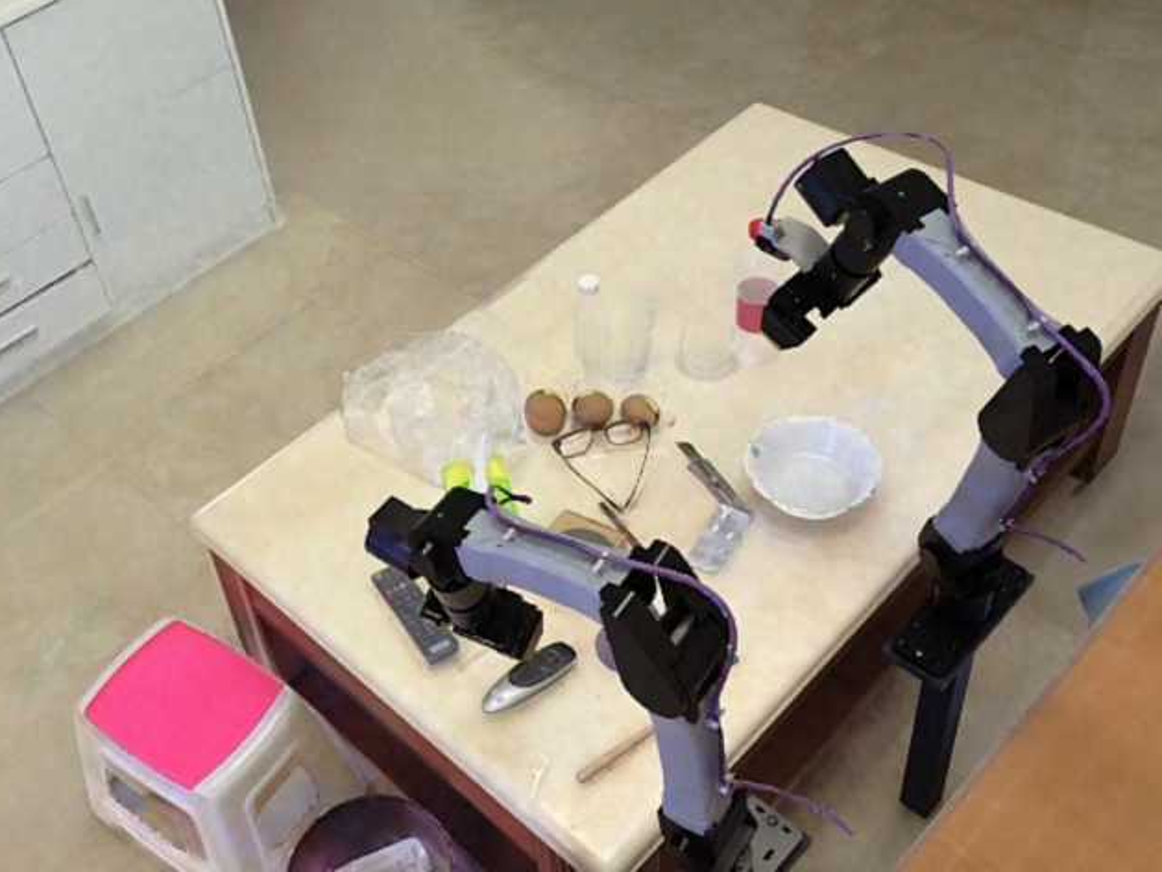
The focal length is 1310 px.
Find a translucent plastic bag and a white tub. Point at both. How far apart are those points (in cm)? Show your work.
Translucent plastic bag: at (401, 412), depth ~ 188.2 cm
White tub: at (826, 475), depth ~ 176.6 cm
Gap in the image plane ~ 58.2 cm
Depth gap = 188.2 - 176.6 = 11.6 cm
Straight-line distance = sqrt(gap in the image plane**2 + depth gap**2) = sqrt(58.2**2 + 11.6**2) = 59.3 cm
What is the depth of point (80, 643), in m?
2.292
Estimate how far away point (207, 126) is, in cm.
286.3
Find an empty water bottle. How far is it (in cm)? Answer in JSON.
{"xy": [590, 344], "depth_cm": 185.4}
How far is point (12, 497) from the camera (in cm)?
258.1
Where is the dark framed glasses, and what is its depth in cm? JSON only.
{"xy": [629, 427], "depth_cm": 184.9}
